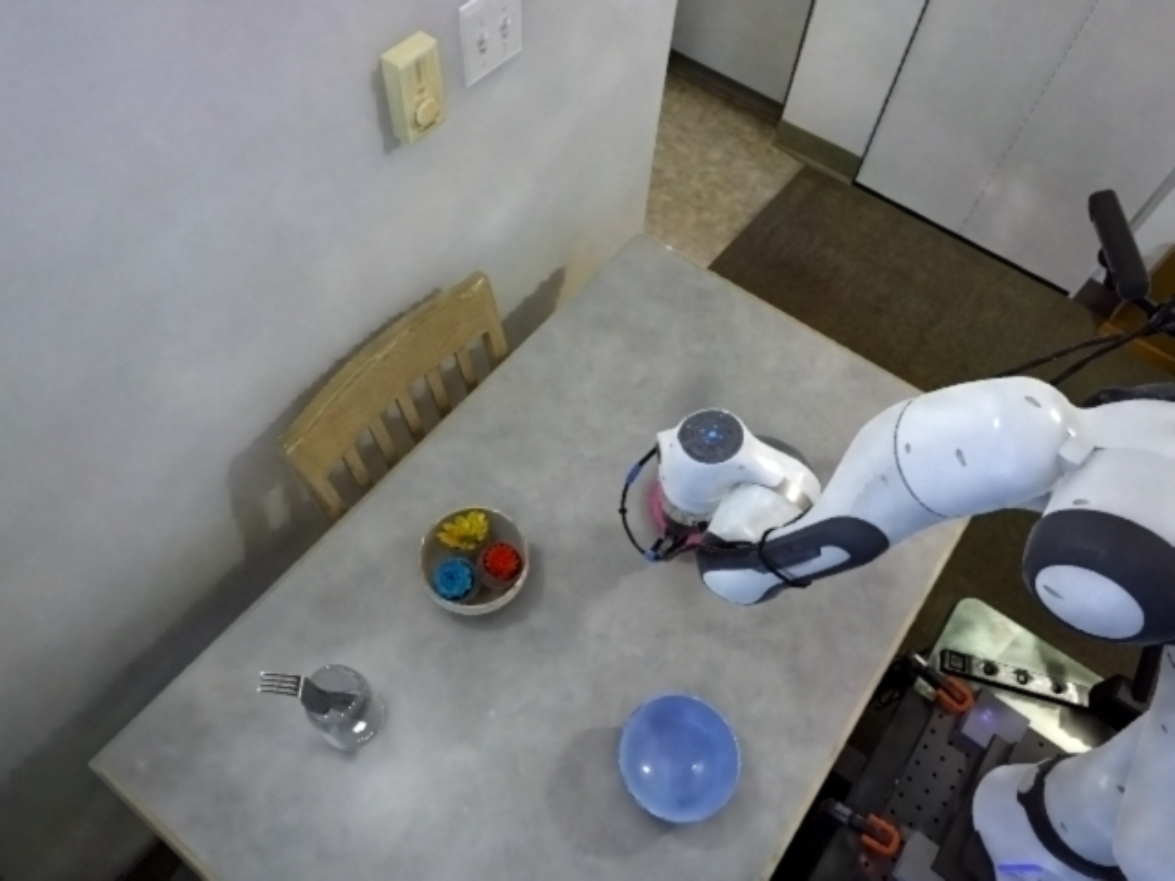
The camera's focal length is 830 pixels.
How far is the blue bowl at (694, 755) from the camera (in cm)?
103.1
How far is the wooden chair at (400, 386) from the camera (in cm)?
129.9
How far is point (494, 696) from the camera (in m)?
1.11
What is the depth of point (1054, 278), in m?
2.57
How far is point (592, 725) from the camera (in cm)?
109.8
